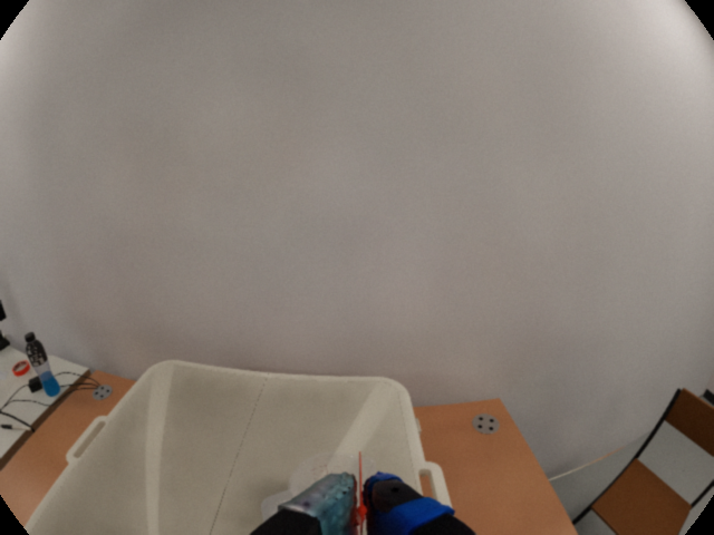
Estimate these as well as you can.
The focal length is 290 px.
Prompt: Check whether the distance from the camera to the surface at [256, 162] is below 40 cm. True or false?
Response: False.

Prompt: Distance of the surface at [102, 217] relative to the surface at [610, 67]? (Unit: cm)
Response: 154.8 cm.

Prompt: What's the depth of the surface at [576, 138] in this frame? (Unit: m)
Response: 0.560 m.

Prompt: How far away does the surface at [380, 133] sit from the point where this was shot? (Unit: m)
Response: 0.563 m.

